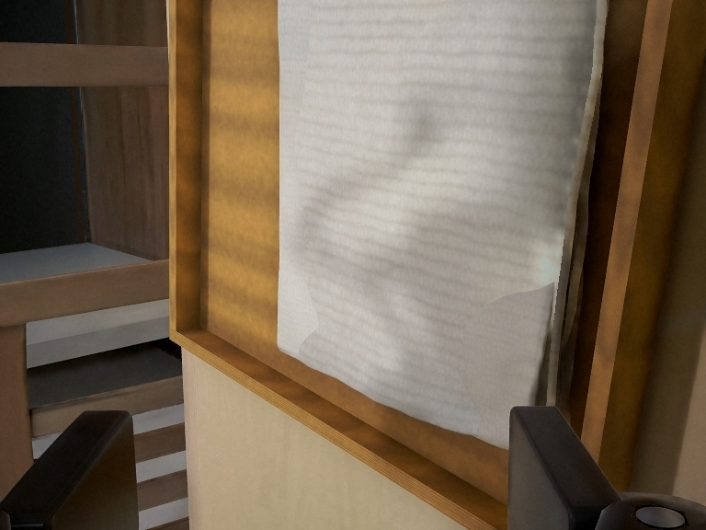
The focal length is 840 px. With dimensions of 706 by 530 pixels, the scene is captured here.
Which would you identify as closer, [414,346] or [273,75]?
[414,346]

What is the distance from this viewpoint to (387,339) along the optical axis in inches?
14.69

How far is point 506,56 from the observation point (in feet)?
0.995

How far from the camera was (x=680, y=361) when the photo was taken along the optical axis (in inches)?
11.43

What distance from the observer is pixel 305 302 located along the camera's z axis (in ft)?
1.390

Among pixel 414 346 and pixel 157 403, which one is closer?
pixel 414 346

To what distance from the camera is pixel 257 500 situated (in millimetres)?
518

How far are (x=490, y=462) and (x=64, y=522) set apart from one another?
277mm

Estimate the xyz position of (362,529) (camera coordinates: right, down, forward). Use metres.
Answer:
(0.005, 0.139, 0.442)

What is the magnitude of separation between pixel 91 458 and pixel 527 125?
22.7 centimetres

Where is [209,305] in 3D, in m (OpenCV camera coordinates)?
(-0.088, 0.025, 0.513)

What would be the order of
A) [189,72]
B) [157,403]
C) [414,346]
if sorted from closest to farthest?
[414,346]
[189,72]
[157,403]

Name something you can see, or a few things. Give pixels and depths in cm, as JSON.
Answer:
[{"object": "wooden tray", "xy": [179, 195], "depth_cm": 49.2}]

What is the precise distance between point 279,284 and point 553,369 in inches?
6.90

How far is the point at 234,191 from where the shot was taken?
0.473 metres

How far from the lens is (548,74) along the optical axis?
0.954 feet

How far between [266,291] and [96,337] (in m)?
1.198

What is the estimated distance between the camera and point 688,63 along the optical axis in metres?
0.263
